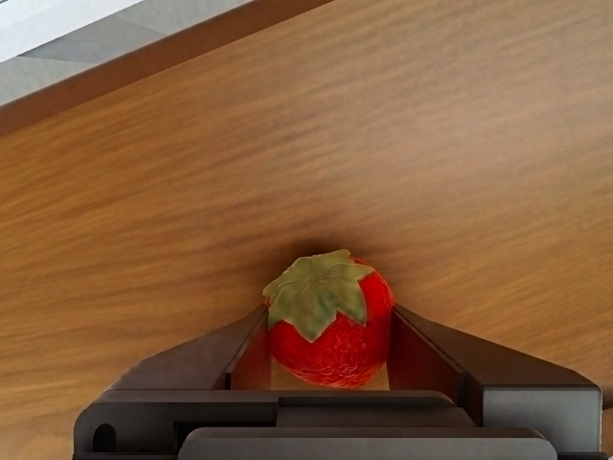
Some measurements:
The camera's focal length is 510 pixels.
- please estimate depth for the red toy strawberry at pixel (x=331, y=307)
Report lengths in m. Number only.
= 0.138
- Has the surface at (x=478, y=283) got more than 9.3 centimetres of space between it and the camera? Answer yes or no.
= Yes.
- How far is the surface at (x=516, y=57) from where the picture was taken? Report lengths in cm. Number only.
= 15.5
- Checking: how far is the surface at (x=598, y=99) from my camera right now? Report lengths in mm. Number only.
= 158
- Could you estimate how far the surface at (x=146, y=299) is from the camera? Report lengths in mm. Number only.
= 176
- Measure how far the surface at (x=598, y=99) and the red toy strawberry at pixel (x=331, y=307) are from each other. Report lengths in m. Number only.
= 0.106
